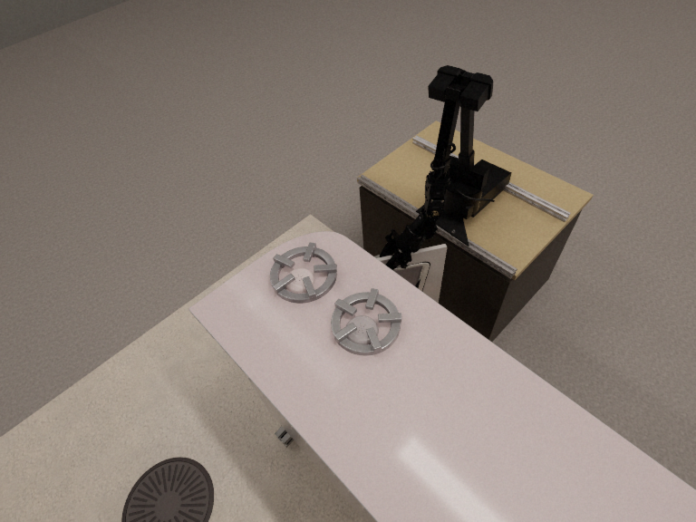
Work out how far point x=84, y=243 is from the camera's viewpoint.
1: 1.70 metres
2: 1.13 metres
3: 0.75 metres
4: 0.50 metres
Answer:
1: 1.70 metres
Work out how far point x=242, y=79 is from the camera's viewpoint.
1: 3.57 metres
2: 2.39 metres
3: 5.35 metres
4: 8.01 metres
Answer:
2: 2.39 metres
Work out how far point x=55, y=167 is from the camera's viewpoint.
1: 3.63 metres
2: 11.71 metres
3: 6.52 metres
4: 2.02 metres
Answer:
4: 2.02 metres
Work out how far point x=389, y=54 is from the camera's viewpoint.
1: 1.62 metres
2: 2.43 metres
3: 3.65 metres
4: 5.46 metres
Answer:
2: 2.43 metres
